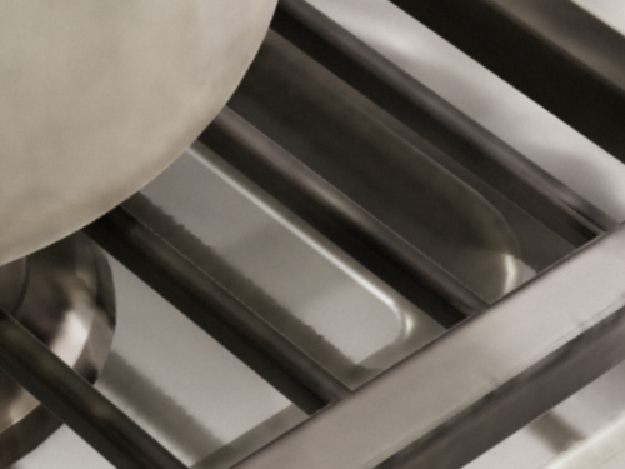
- Please estimate how far the hob grate at (601, 78) lies from pixel (324, 268).
Options: 6.1 inches | 3.2 inches
- 3.2 inches
- Please estimate how far pixel (526, 184) lies from pixel (115, 50).
Options: 4.2 inches | 6.6 inches | 16.8 inches | 10.6 inches
- 4.2 inches
- Please estimate how far pixel (486, 96) lies from pixel (550, 4).
Options: 1.9 inches | 1.0 inches
- 1.9 inches
- Please estimate how far pixel (66, 354) lies from pixel (59, 173).
Options: 8.0 inches | 4.1 inches
- 4.1 inches
- Depth check: is pixel (115, 50) in front of pixel (324, 268) from the camera's point of view?
Options: Yes | No
- Yes
